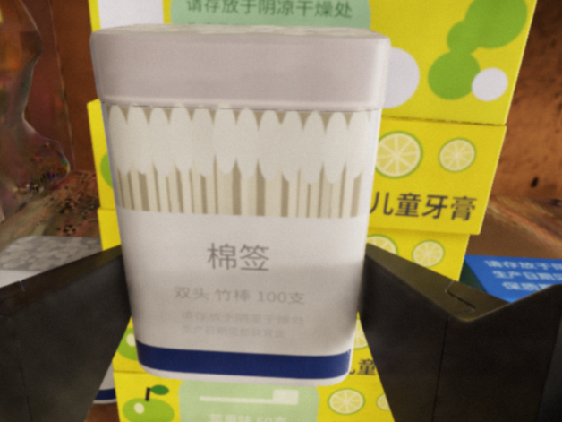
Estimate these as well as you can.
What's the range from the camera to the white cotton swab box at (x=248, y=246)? 9.6 cm
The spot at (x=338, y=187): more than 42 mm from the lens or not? yes
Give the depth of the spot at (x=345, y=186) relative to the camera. 9.0 cm
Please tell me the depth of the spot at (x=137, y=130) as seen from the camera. 8.6 cm
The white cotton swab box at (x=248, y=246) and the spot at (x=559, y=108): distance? 53.5 cm
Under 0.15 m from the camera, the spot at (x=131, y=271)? yes
